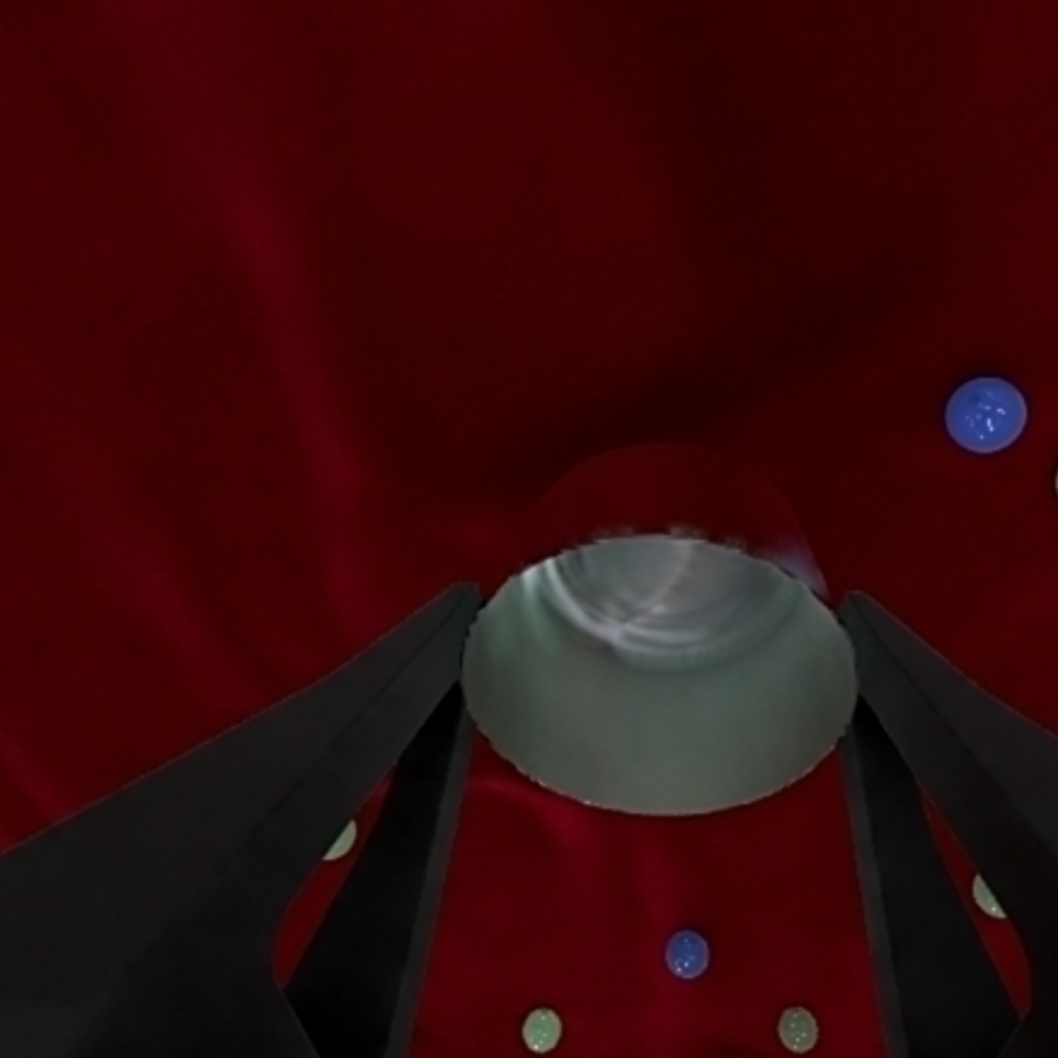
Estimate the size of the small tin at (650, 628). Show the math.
Real size: about 5.2 cm
Endpoints: (510, 552), (842, 733)
Apparent size = sqrt((842 - 510)^2 + (733 - 552)^2) = 378 px
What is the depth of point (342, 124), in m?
0.126
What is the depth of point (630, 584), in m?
0.134
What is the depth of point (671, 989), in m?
0.286
